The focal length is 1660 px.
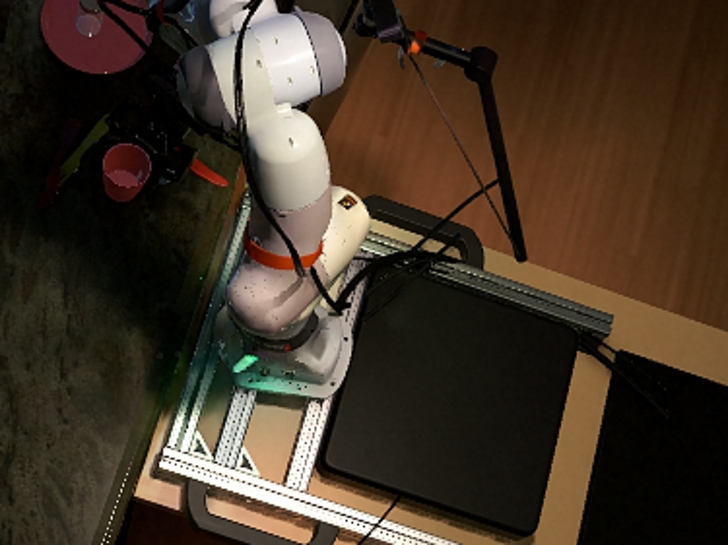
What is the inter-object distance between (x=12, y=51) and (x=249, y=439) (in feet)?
2.462

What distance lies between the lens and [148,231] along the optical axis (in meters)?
2.673

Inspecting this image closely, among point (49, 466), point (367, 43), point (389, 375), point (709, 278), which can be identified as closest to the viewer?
point (49, 466)

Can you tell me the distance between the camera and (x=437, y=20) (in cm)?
403.2

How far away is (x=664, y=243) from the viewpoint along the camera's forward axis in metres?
3.968

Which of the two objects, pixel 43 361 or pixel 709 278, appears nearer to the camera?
pixel 43 361

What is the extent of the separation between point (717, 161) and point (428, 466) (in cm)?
172.7

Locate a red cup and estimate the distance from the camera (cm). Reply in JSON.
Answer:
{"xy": [123, 167], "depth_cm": 269.0}

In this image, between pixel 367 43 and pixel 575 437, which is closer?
pixel 575 437

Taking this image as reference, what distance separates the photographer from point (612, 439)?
2778 millimetres

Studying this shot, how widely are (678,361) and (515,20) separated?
1.441 meters

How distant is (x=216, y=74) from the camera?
6.780ft

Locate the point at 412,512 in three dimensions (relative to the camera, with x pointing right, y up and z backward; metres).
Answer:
(0.078, -0.386, -2.665)

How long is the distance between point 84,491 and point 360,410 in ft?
1.498

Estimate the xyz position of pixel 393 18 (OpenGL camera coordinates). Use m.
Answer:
(0.041, 0.360, -2.367)

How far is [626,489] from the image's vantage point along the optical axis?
275.3cm

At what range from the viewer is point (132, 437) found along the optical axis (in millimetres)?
2548

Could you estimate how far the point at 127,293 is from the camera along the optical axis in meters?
2.627
